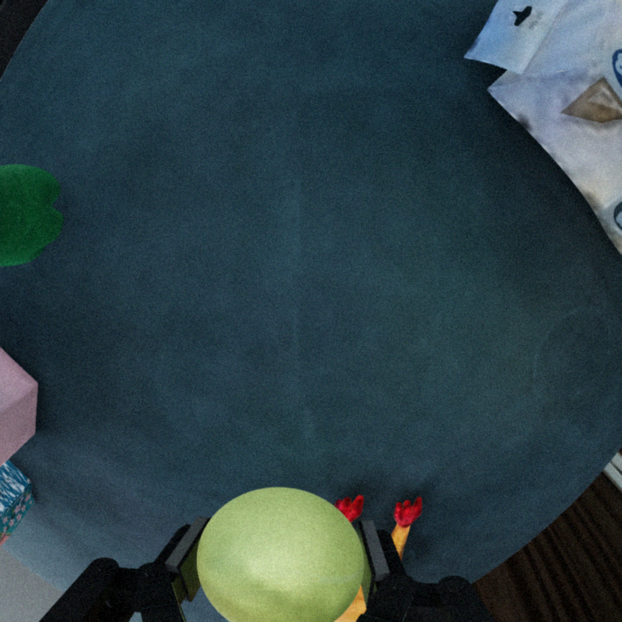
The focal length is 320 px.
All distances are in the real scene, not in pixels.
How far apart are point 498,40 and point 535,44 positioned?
0.02 meters

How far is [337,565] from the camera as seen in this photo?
8.2cm

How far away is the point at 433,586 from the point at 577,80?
0.21m

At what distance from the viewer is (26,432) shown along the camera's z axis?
19.3 centimetres

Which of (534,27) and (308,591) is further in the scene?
(534,27)

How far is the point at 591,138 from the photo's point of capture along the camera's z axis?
4.07 inches

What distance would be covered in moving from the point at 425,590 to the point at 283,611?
4.8cm

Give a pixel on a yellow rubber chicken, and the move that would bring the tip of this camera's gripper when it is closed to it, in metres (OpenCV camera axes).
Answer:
[409,515], offset (0.087, 0.055, 0.083)

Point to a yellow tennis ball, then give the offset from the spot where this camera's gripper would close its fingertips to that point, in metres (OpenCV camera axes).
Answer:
[238, 560], offset (-0.011, -0.023, -0.042)

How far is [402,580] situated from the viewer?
0.08m

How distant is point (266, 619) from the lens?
0.223 feet

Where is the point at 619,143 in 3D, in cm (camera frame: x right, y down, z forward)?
(14.9, -8.1, 8.8)

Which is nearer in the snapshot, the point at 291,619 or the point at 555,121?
the point at 291,619

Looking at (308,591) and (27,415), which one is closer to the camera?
(308,591)

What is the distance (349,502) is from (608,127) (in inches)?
10.91

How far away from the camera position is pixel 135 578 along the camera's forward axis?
0.07 m

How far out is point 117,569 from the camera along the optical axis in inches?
2.83

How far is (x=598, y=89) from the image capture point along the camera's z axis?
76 millimetres

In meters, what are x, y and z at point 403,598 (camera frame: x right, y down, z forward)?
(0.029, 0.091, 0.070)
